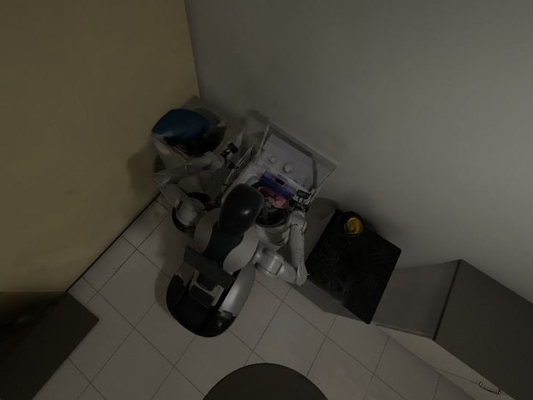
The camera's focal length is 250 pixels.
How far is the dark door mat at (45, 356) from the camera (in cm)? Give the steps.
Real span ≈ 39.9 cm
Opposite edges: (24, 336), (58, 367)
Span in pixels = √((58 - 24)² + (367 - 336)²) = 46 px
Distance from the camera = focal length × real span / span in pixels = 250 × 39.9 / 46 = 216.8 cm
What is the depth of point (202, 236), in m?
1.20
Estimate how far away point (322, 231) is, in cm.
182.2
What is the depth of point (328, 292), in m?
1.65
